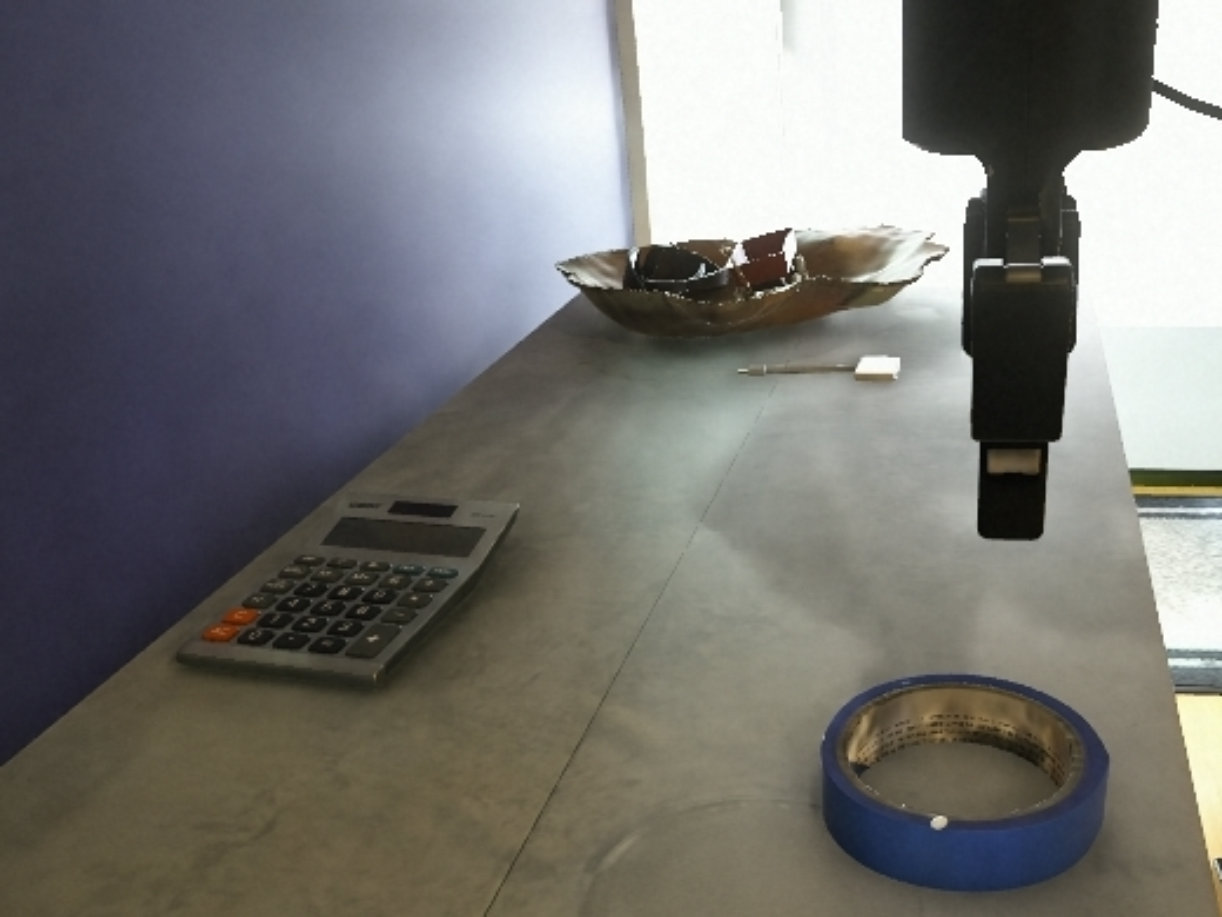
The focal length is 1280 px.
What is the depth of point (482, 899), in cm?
40.6
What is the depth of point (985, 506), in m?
0.427
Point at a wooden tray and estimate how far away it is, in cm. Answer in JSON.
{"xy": [858, 273], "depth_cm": 103.4}
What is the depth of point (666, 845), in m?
0.427
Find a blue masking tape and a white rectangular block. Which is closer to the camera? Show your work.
Blue masking tape: pixel (1004, 704), depth ≈ 45.9 cm
White rectangular block: pixel (889, 365), depth ≈ 87.7 cm
Compare the depths: 45.9 < 87.7
Closer: blue masking tape
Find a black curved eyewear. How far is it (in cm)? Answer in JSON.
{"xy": [659, 262], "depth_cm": 102.3}
